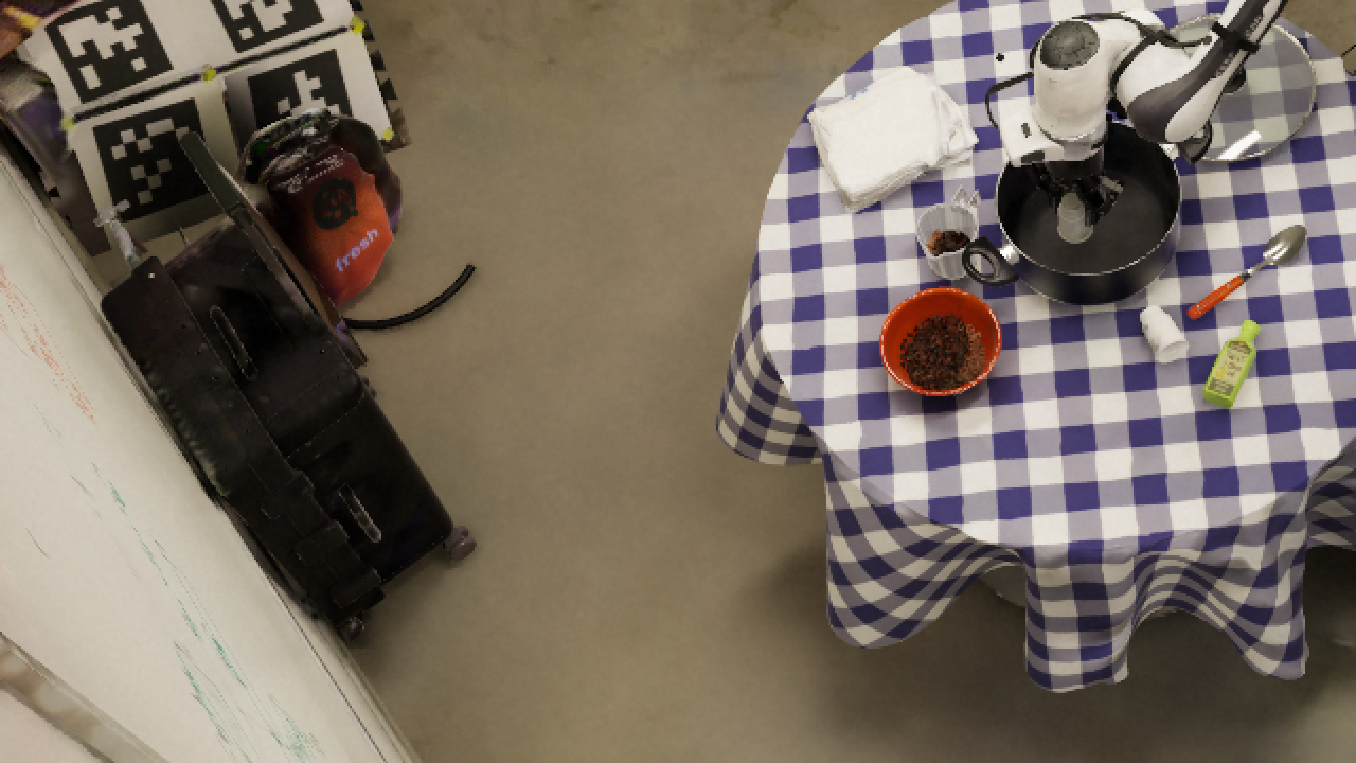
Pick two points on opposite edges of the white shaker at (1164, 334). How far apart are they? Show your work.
Real span ≈ 7.6 cm
Edges: (1150, 306), (1176, 357)
Apparent span = √((1176 - 1150)² + (357 - 306)²) = 57 px
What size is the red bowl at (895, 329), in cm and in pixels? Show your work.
Real span ≈ 16.3 cm
Edges: (879, 342), (1002, 342)
Apparent span = 1002 - 879 = 123 px
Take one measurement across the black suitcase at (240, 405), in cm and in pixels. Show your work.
Real span ≈ 27.1 cm
Edges: (186, 443), (336, 339)
Apparent span = √((336 - 186)² + (443 - 339)²) = 183 px
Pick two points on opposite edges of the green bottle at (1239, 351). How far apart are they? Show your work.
Real span ≈ 12.4 cm
Edges: (1214, 402), (1254, 322)
Apparent span = √((1254 - 1214)² + (402 - 322)²) = 89 px
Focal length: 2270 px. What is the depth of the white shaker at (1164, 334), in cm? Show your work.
Distance from the camera = focal length × real span / apparent span = 2270 × 7.6 / 57 = 302.7 cm
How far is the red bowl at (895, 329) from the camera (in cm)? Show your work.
Distance from the camera = focal length × real span / apparent span = 2270 × 16.3 / 123 = 300.8 cm
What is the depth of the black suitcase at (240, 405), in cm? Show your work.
Distance from the camera = focal length × real span / apparent span = 2270 × 27.1 / 183 = 336.2 cm
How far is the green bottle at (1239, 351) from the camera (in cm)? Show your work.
Distance from the camera = focal length × real span / apparent span = 2270 × 12.4 / 89 = 316.3 cm
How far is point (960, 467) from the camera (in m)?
3.00
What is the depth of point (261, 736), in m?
2.25
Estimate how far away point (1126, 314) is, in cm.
304.9
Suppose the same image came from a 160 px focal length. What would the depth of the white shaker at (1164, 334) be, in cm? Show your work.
Distance from the camera = focal length × real span / apparent span = 160 × 7.6 / 57 = 21.3 cm
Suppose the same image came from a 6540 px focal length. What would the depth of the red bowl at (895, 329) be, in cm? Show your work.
Distance from the camera = focal length × real span / apparent span = 6540 × 16.3 / 123 = 866.7 cm
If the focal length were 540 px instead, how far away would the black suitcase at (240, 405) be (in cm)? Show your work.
Distance from the camera = focal length × real span / apparent span = 540 × 27.1 / 183 = 80.0 cm
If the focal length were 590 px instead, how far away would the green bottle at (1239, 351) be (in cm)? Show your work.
Distance from the camera = focal length × real span / apparent span = 590 × 12.4 / 89 = 82.2 cm
